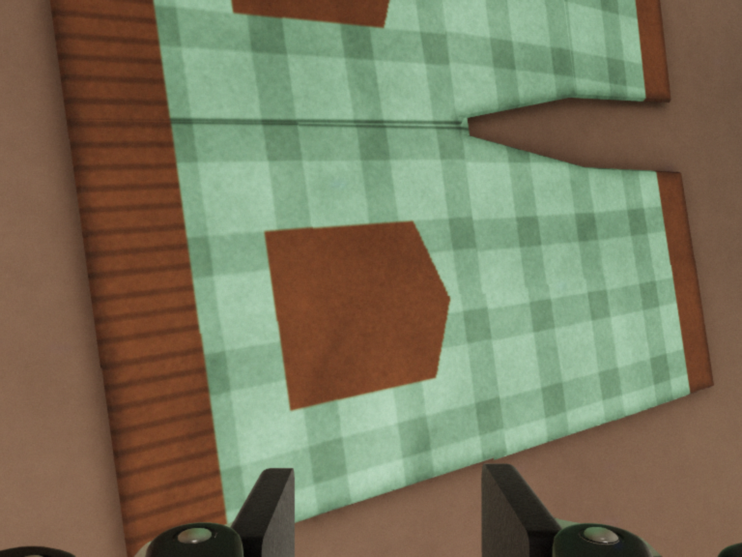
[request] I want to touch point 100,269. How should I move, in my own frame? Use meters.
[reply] left 0.090; up 0.050; forward 0.075
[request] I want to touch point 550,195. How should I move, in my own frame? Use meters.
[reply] right 0.084; up 0.088; forward 0.180
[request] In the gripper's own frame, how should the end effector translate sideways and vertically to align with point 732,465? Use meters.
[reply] right 0.210; down 0.062
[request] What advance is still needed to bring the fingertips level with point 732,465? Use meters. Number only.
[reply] 0.247
